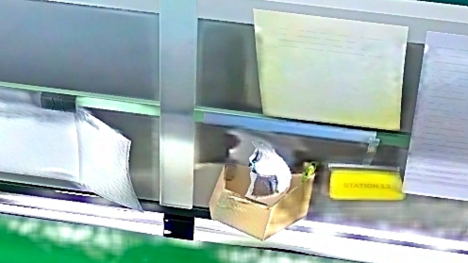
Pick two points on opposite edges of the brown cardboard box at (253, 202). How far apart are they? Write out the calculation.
Physical size ≈ 13.3 cm
Edges: (210, 198), (307, 209)
Size in pixels = √((307 − 210)² + (209 − 198)²) = 98 px
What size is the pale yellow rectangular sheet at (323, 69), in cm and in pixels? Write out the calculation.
Physical size ≈ 17.3 cm
Edges: (257, 62), (402, 78)
Size in pixels = √((402 − 257)² + (78 − 62)²) = 146 px
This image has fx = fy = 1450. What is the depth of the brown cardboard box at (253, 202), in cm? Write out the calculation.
Distance from the camera = focal length × physical size / size in pixels = 1450 × 13.3 / 98 = 196.8 cm
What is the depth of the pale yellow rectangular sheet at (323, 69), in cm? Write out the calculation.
Distance from the camera = focal length × physical size / size in pixels = 1450 × 17.3 / 146 = 171.8 cm
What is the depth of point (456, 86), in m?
1.722
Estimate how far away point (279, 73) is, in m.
1.757
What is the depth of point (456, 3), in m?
2.317
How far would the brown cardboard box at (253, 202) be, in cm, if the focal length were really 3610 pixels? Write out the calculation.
Distance from the camera = focal length × physical size / size in pixels = 3610 × 13.3 / 98 = 489.9 cm
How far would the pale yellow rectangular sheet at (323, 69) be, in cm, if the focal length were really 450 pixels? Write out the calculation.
Distance from the camera = focal length × physical size / size in pixels = 450 × 17.3 / 146 = 53.3 cm
